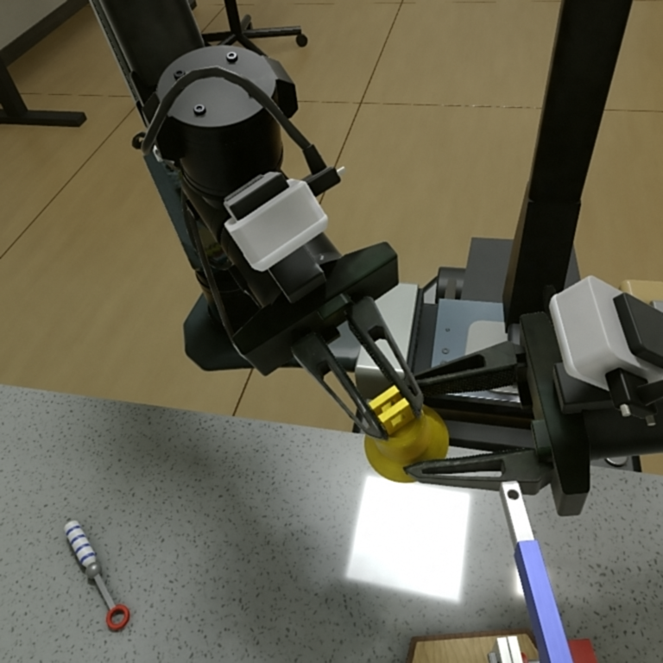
From this vantage point, how far off is the blue bar at (540, 612)?
Looks like 8.6 inches.
Determine whether the spot at (514, 398) is positioned farther from the camera than the spot at (628, 541). Answer yes or no.
Yes.
Depth estimate for the spot at (122, 634), please.
Somewhere near 18.3 inches.
how far between the spot at (628, 541) and the blue bar at (540, 612)
My estimate is 12.2 inches.
Give the depth of the spot at (428, 287) relative to the camera.
Somewhere near 53.8 inches.
Looking at this photo, what's the depth of the spot at (115, 628)?
About 18.2 inches from the camera.
Tell me how far into the scene the spot at (348, 513) sits, measured from the camera.
Approximately 20.2 inches.
